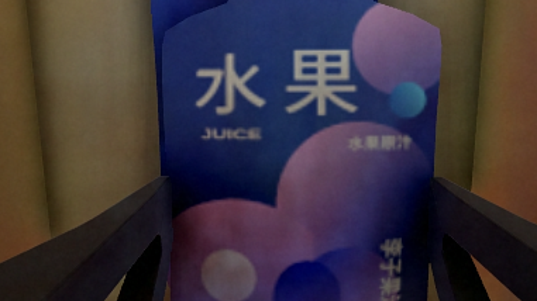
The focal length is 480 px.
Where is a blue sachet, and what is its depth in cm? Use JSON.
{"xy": [354, 82], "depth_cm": 11.4}
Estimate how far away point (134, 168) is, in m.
0.158
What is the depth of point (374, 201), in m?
0.115
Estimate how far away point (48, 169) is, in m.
0.157
